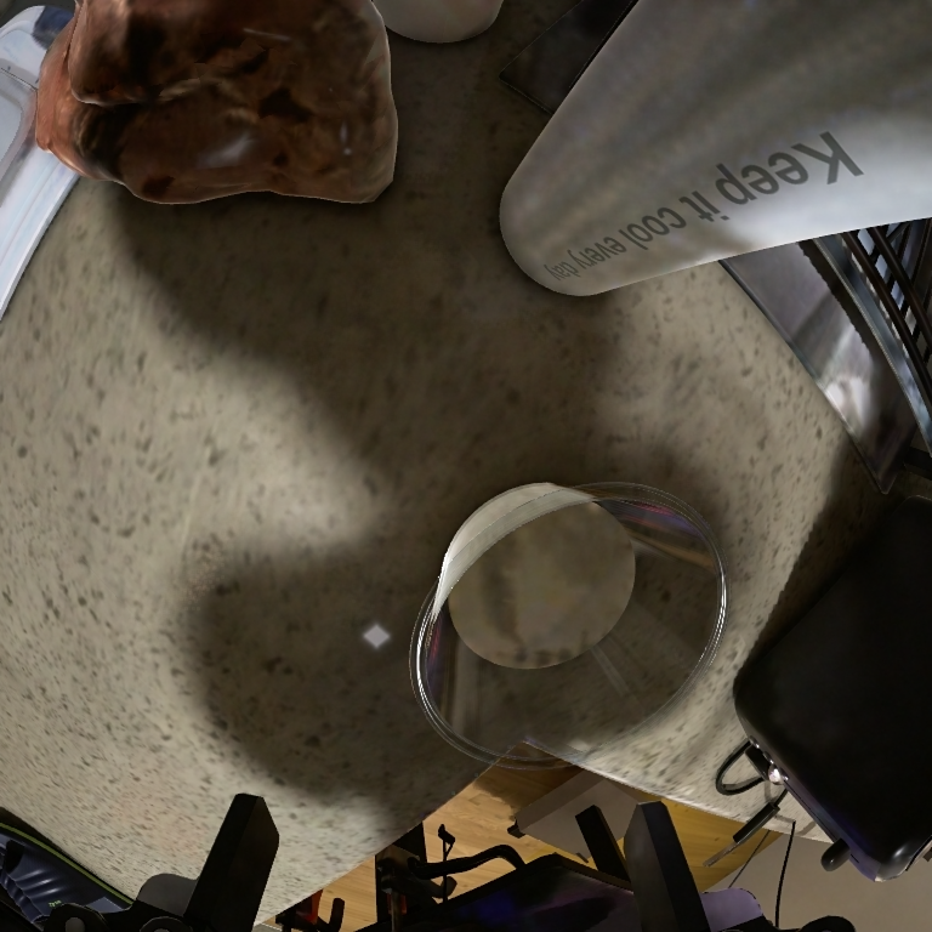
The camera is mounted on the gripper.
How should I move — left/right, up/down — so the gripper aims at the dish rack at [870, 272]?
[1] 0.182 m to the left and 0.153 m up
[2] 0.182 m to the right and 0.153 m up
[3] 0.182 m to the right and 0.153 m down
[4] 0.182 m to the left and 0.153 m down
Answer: [2] 0.182 m to the right and 0.153 m up
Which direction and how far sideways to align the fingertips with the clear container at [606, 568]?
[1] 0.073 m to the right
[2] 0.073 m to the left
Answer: [1] 0.073 m to the right
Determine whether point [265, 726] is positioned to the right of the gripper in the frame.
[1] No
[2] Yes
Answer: [1] No
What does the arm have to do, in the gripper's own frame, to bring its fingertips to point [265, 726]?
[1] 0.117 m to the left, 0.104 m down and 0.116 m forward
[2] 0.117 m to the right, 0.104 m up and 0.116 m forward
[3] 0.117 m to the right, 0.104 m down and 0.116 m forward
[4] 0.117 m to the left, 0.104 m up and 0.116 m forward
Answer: [1] 0.117 m to the left, 0.104 m down and 0.116 m forward
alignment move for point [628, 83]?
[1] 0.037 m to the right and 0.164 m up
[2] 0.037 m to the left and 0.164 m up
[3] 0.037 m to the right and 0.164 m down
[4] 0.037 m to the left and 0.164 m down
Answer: [1] 0.037 m to the right and 0.164 m up
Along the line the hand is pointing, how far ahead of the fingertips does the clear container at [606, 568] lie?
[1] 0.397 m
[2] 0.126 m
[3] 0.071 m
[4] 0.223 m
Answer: [2] 0.126 m
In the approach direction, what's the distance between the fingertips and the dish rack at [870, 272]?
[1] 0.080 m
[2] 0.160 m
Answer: [1] 0.080 m
